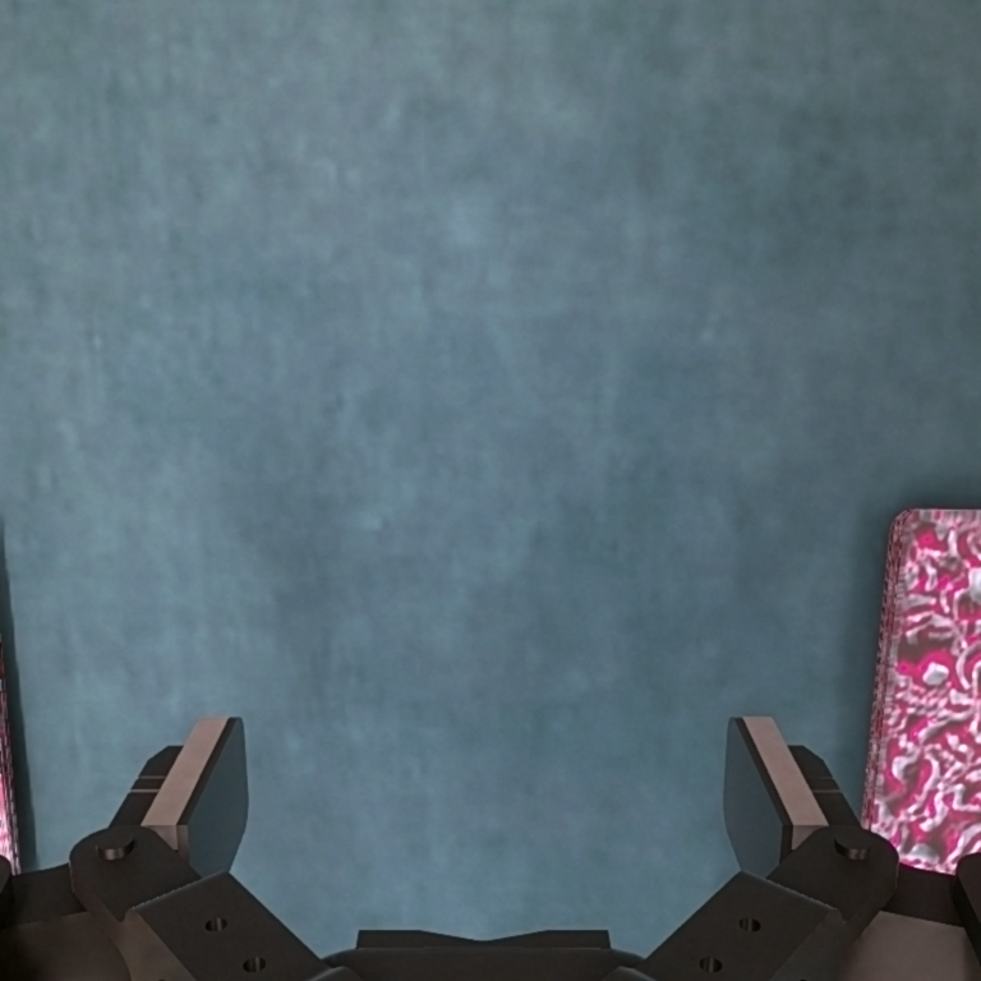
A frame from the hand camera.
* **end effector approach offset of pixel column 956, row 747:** 1 in.
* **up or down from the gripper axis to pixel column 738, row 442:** Up.
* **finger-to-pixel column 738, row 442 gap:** 3 in.
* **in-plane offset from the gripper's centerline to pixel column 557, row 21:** Right 1 in, then up 5 in.
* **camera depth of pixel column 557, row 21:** 8 in.
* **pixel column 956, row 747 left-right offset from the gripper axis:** Right 4 in.
